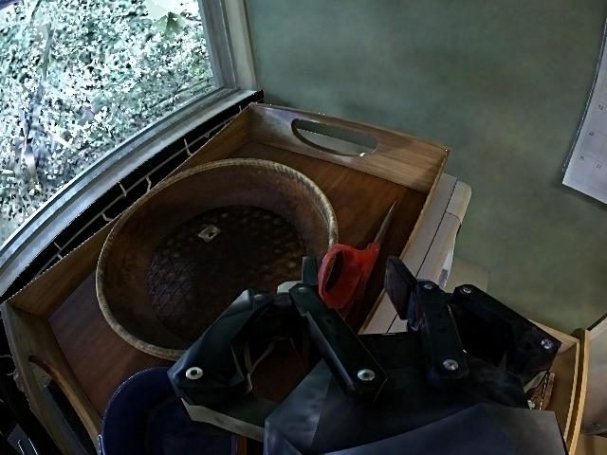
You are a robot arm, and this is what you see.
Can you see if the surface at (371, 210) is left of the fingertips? No
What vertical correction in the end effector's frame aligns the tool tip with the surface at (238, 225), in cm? The up/down move of the end effector in its own frame that lines it up with the surface at (238, 225) is 2.4 centimeters down.
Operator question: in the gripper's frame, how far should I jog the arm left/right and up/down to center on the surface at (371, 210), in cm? You'd move 5.8 centimeters to the right and 1.0 centimeters down.
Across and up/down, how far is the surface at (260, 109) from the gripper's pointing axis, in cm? Aligning the claw with the surface at (260, 109) in the gripper's own frame takes 9.7 centimeters to the left and 12.8 centimeters up.
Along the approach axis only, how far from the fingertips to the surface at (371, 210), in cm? That'd be 18.2 centimeters.
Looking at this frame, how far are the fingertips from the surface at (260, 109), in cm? Around 38.2 centimeters, I'd say.
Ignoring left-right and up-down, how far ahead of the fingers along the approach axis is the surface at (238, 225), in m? Still 0.170 meters.
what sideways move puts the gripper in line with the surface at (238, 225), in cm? Probably 10.3 centimeters to the left.
